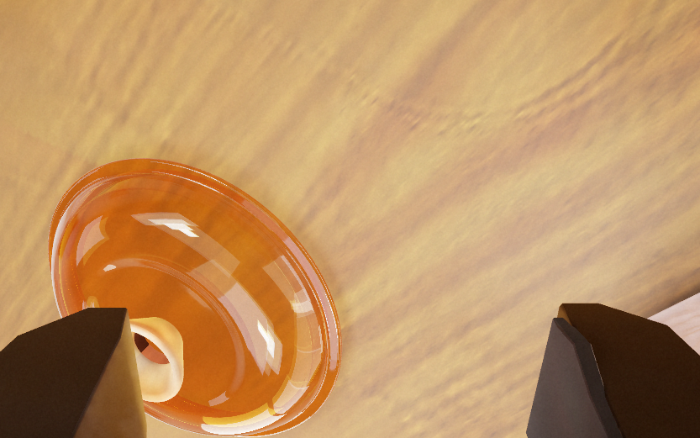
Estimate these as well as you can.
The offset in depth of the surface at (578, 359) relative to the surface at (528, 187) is -71 millimeters.
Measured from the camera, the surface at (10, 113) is 187 millimeters away.
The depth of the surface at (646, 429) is 68 millimeters.
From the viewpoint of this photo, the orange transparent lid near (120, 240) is 172 millimeters away.
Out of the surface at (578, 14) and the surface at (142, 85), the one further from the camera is the surface at (142, 85).
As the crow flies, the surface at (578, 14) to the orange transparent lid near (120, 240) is 112 millimeters.
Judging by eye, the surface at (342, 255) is 172 millimeters from the camera.
